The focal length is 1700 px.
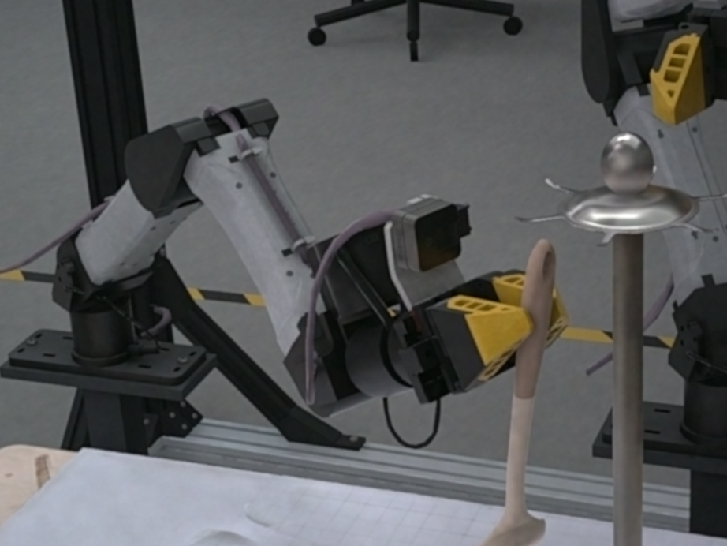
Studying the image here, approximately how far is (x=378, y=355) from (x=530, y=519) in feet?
0.524

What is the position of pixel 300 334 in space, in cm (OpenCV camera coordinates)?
(-4.9, 4.7, 130.5)

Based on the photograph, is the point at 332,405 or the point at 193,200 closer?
the point at 332,405

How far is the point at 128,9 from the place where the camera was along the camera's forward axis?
264.3 cm

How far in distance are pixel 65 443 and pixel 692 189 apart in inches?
58.63

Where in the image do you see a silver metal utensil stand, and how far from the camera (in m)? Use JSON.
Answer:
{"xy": [625, 174], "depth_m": 1.004}

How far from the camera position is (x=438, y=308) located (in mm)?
1137

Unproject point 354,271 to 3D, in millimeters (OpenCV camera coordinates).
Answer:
(-7, -1, 1221)

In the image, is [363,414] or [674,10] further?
[363,414]

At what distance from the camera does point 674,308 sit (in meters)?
1.482

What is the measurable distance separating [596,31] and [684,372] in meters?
0.310

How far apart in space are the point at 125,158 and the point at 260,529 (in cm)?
33.6

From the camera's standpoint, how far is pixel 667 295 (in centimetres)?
148.2

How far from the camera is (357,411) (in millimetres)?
2998

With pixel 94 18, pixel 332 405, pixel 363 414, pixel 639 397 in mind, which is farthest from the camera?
pixel 363 414

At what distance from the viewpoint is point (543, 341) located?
112.8 cm

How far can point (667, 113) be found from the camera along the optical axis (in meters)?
1.153

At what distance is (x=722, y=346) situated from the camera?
1.417 meters
